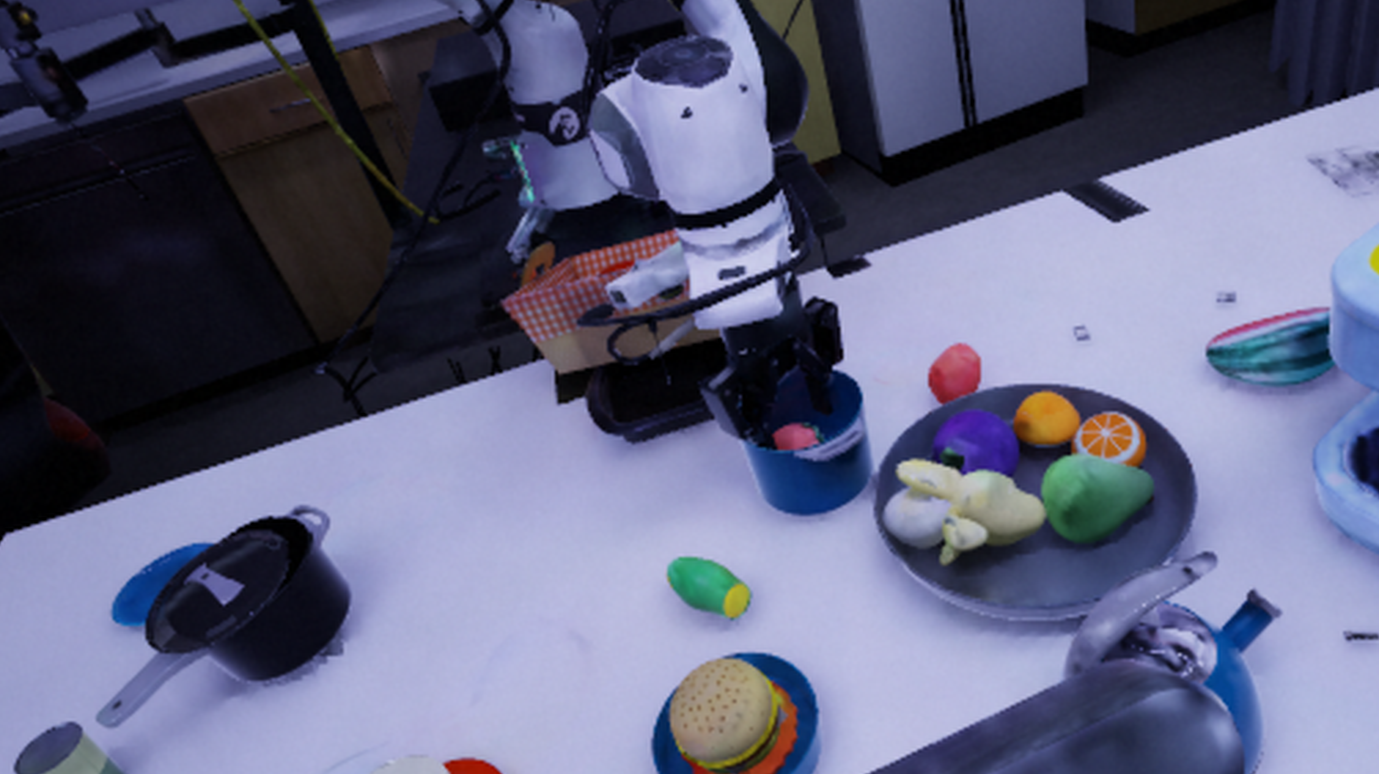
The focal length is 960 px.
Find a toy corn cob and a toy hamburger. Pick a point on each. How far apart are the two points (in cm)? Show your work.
Toy corn cob: at (693, 585), depth ≈ 73.7 cm
Toy hamburger: at (740, 739), depth ≈ 60.5 cm
Offset across the image ≈ 7.5 cm
Depth offset = 73.7 - 60.5 = 13.2 cm
Straight-line distance = √(offset across the image² + depth offset²) = √(7.5² + 13.2²) = 15.2 cm
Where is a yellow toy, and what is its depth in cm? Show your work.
Location: (1012, 514)
Edges: (887, 505), (1037, 528)
Size in the image = √((1037 - 887)² + (528 - 505)²) = 152 px
True size ≈ 11.4 cm
Distance = focal length · true size / size in the image = 960 · 11.4 / 152 = 72.0 cm
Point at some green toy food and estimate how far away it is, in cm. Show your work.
Location: (1069, 506)
Edges: (1043, 498), (1153, 498)
Size in the image = 1153 - 1043 = 110 px
True size ≈ 8.5 cm
Distance = focal length · true size / size in the image = 960 · 8.5 / 110 = 74.2 cm
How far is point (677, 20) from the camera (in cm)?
180.9
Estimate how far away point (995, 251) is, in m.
1.144
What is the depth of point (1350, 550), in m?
0.697
